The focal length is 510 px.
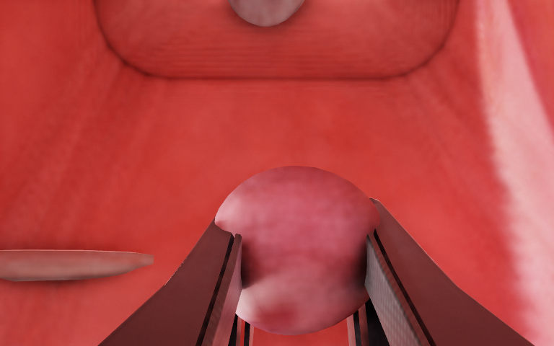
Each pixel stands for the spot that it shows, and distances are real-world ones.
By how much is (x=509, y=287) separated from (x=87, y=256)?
4.91 inches

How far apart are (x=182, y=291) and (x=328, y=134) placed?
5.52 inches

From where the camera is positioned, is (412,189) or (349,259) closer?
(349,259)

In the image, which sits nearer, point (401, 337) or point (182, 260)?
point (401, 337)

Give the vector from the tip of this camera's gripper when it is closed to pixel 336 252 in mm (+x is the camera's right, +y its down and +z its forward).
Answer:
(6, 3, -21)

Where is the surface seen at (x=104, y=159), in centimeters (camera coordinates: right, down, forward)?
(-6.3, -0.5, 18.6)

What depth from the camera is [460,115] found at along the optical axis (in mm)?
198

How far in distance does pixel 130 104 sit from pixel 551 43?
0.155 meters

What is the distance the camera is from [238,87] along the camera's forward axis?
0.225 metres

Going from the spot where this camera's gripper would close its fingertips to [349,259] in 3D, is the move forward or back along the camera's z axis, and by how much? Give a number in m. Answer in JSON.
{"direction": "back", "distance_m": 0.021}

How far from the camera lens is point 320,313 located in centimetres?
8.7

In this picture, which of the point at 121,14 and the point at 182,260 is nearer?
the point at 182,260

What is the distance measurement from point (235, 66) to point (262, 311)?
0.516 ft

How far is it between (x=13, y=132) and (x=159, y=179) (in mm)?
50

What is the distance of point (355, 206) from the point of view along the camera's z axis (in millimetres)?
89

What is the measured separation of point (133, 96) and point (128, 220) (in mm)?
67

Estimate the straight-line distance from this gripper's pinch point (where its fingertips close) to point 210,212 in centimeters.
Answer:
7.1

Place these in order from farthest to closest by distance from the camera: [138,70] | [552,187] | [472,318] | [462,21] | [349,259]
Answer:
[138,70] > [462,21] > [552,187] > [349,259] > [472,318]

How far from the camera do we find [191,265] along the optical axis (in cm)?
7.6

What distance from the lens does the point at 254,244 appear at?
0.281ft

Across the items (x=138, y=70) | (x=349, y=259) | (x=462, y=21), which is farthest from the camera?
(x=138, y=70)

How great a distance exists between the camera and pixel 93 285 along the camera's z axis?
0.493 feet

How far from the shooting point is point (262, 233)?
8.6cm

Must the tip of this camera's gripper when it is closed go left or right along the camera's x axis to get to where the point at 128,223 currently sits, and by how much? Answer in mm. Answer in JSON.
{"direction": "left", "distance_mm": 53}

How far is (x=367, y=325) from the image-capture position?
95mm

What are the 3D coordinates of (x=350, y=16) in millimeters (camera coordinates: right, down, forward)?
(31, -66, 215)

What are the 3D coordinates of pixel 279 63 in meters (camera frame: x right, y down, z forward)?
(0.001, -0.049, 0.226)
